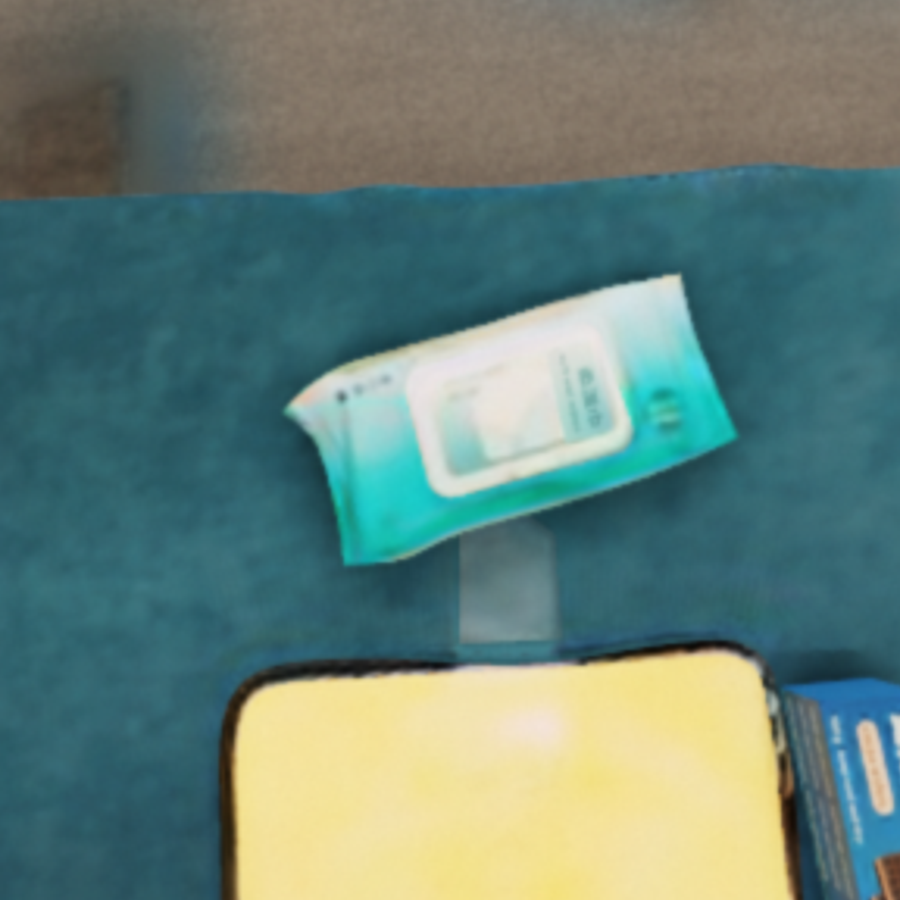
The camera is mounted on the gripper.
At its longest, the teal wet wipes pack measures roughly 20.5 cm.
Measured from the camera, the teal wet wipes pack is 43.7 cm away.
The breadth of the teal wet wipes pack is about 9.5 cm.
